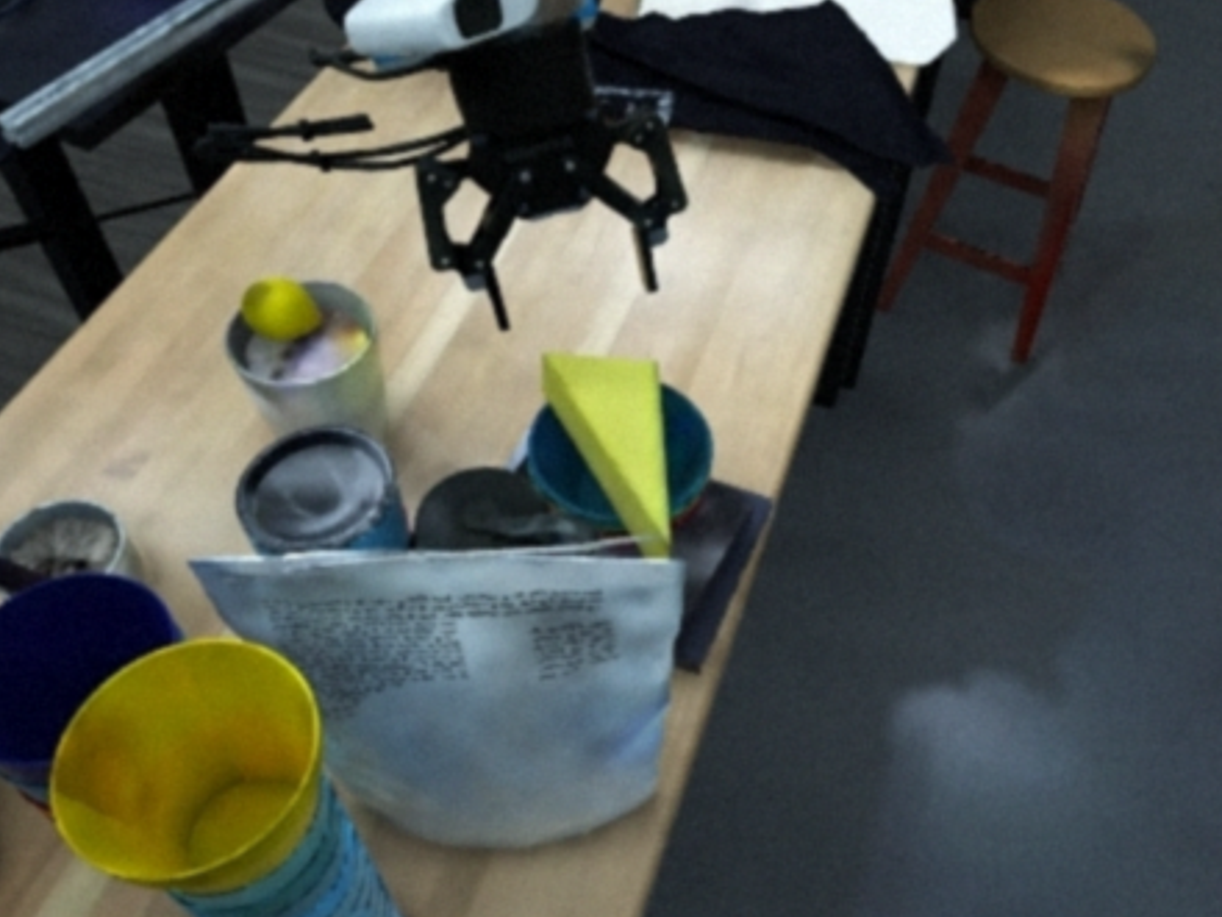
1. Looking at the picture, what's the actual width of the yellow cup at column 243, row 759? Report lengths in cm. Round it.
9cm
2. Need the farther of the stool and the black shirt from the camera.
the stool
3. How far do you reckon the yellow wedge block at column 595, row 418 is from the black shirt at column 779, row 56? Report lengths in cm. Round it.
67cm
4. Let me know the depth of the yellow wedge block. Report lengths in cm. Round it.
67cm
